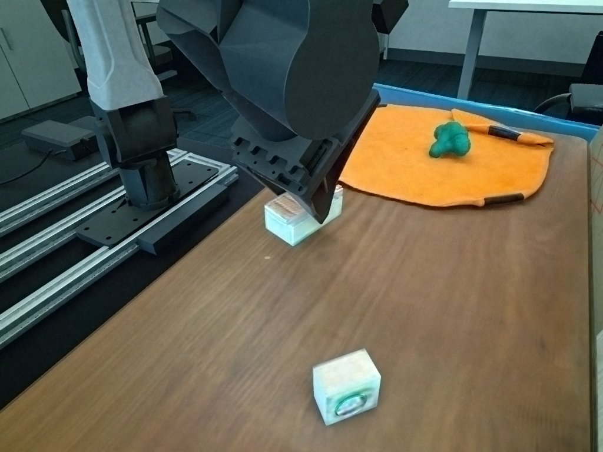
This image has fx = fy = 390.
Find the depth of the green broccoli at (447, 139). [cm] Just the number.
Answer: 50.0
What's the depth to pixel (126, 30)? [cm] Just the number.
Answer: 37.9
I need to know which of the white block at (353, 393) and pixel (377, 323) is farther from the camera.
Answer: pixel (377, 323)
